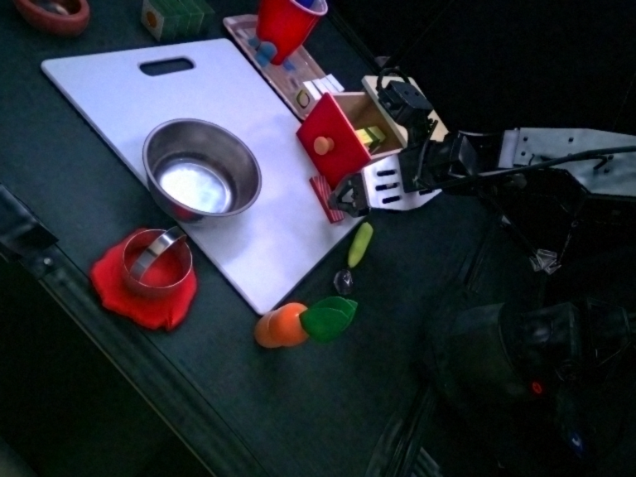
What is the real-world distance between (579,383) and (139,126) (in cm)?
57.3

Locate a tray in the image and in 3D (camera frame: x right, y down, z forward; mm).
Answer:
[303,61], at (-28, -340, 630)

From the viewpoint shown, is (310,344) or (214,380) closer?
(214,380)

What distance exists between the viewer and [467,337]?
44.3 cm

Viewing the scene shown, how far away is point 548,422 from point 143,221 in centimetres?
55.7

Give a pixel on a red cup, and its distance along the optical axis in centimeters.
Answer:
(281, 35), 51.8 centimeters

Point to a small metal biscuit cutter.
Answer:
[163,238]

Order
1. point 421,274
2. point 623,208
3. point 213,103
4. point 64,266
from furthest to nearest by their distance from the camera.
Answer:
point 421,274 > point 213,103 > point 64,266 > point 623,208

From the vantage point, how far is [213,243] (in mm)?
365

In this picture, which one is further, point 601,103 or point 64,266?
point 601,103

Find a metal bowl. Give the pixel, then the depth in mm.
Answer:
[190, 176], 383 mm

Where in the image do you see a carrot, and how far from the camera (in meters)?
[325, 325], 0.272 meters

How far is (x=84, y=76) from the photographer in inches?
14.42

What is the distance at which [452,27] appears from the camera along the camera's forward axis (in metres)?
0.667

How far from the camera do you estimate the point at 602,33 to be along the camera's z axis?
0.559 meters

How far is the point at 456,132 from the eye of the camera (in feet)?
1.073

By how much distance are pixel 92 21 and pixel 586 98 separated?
811 millimetres

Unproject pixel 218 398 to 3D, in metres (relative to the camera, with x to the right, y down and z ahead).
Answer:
(-0.094, 0.151, 0.309)

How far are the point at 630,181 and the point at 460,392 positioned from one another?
31.4 centimetres

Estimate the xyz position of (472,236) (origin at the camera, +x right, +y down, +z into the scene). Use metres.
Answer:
(0.331, -0.004, 0.702)

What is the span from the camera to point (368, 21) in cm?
74.5

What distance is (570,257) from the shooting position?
0.753m
